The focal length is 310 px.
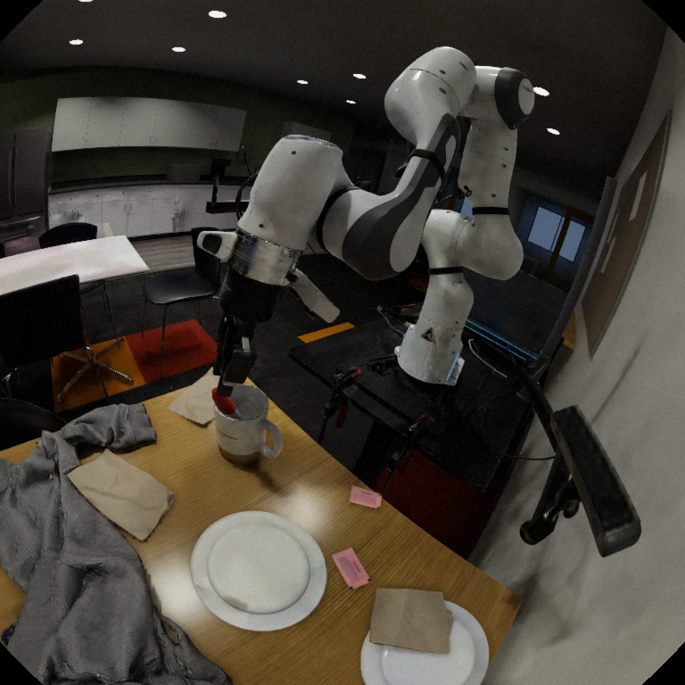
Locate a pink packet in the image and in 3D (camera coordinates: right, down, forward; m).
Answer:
(357, 579), at (0.021, 0.332, 0.352)

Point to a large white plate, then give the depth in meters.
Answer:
(229, 566), 0.322 meters

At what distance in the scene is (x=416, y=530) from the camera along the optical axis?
44.2cm

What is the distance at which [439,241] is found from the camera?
0.626m

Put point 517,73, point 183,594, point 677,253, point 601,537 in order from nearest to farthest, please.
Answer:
point 601,537 → point 183,594 → point 517,73 → point 677,253

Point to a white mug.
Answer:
(229,435)

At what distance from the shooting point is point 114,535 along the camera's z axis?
290 millimetres

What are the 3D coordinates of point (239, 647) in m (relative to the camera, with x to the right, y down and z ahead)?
(-0.124, 0.366, 0.234)

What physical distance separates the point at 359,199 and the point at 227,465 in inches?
17.92

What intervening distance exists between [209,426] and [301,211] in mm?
431

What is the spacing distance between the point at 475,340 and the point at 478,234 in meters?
0.591

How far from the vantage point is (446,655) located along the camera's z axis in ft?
0.810

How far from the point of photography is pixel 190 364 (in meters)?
1.871

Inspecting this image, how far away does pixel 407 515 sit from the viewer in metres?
1.287

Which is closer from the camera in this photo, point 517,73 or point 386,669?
point 386,669

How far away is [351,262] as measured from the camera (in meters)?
0.353

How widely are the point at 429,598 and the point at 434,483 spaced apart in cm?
126.7

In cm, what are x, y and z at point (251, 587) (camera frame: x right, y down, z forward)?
(-11.6, 31.5, 30.5)

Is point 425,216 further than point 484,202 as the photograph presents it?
No

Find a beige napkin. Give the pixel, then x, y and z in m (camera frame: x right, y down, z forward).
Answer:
(119, 481), at (-0.354, 0.221, 0.377)

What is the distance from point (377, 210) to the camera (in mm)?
318
